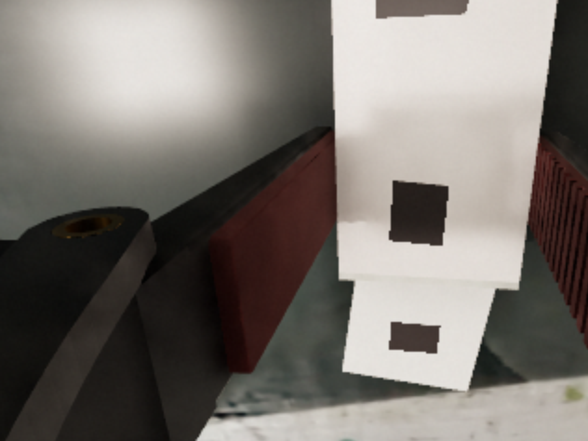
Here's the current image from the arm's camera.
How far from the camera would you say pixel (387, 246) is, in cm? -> 11.8 cm
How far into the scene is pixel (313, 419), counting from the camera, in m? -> 0.197 m
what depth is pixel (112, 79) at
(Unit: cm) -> 16.2 cm
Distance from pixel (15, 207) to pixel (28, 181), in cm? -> 1.2 cm
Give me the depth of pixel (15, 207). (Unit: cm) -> 19.3 cm
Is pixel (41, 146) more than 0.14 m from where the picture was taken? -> Yes
